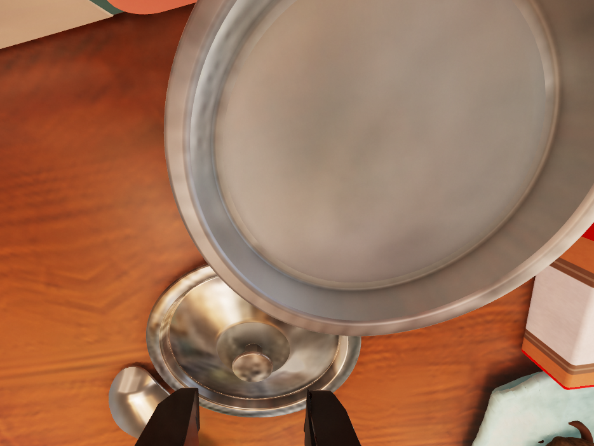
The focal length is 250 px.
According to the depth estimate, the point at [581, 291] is 10.9 centimetres from the camera.
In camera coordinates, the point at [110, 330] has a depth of 11.5 centimetres.
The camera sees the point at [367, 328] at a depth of 5.1 centimetres.
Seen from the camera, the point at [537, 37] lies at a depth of 3.7 centimetres.
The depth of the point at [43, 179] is 8.1 centimetres.
